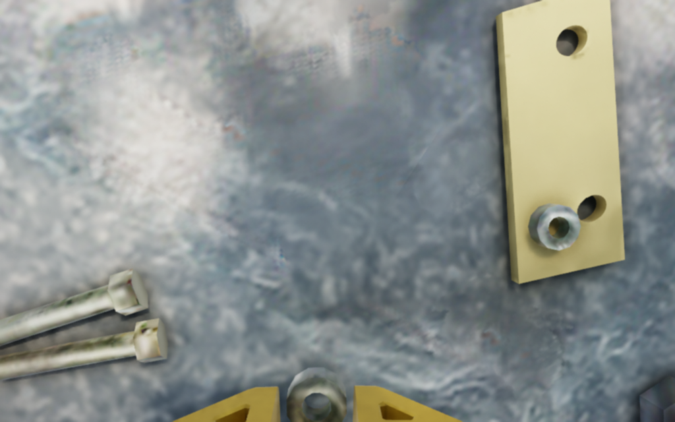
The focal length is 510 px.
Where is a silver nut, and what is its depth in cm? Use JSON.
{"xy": [310, 378], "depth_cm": 8.8}
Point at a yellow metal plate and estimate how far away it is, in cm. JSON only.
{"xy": [571, 115], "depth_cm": 12.1}
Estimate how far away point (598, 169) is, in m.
0.123
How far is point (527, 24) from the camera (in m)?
0.118
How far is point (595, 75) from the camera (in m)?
0.121
